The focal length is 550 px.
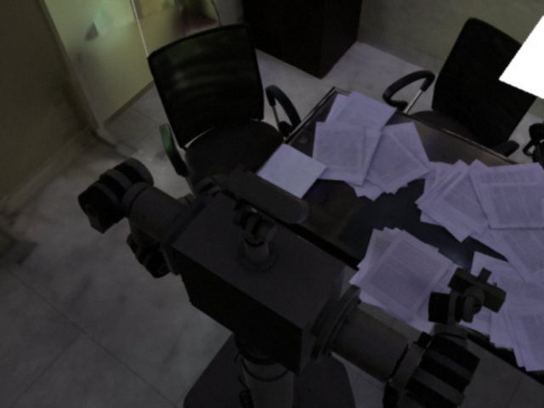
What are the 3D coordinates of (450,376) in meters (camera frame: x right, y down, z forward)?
(0.325, 0.314, 1.000)

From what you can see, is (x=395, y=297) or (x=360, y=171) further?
(x=360, y=171)

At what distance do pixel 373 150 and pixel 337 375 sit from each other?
908 millimetres

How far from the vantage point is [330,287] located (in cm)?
105.1

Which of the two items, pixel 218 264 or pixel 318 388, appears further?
pixel 318 388

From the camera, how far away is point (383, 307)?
73.90 inches

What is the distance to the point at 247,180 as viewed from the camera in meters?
0.975

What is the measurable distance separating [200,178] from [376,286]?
1.017 meters

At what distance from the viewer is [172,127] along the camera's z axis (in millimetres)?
2544

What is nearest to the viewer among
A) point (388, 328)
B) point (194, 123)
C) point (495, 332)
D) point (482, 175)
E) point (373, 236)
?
point (388, 328)

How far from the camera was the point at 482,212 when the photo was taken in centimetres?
208.3

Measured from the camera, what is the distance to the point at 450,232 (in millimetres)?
2027

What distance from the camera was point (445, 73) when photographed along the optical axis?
8.668ft

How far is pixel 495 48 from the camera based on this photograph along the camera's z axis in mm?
2440

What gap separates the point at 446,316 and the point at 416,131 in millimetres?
1130

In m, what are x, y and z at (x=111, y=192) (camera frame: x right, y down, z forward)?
(-0.365, -0.026, 1.247)

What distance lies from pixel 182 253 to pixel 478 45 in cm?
196.3
